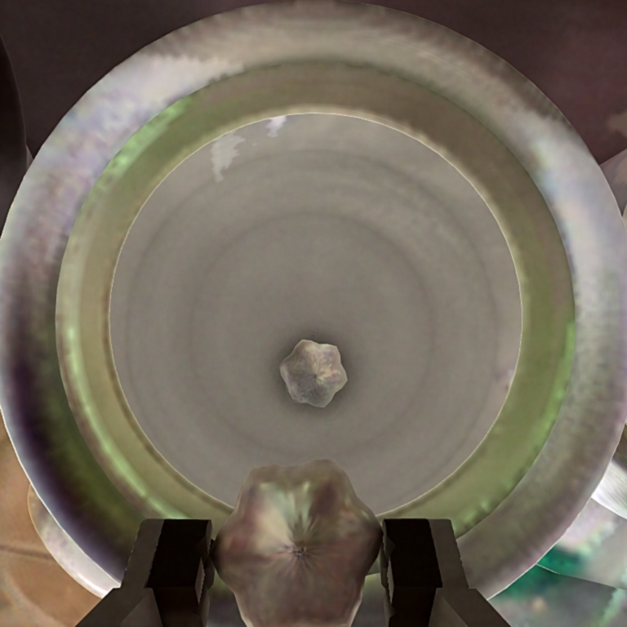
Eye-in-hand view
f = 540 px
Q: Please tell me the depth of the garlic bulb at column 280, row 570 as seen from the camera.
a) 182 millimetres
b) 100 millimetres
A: b
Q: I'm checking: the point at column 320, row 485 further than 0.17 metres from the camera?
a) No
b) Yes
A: a
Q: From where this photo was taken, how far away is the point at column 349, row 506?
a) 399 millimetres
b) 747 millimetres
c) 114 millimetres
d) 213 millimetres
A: c
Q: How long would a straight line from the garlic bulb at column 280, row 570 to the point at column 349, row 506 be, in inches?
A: 0.8 inches.
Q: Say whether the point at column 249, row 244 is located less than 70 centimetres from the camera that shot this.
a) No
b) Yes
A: b
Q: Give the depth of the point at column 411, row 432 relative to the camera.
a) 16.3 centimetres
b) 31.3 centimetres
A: b
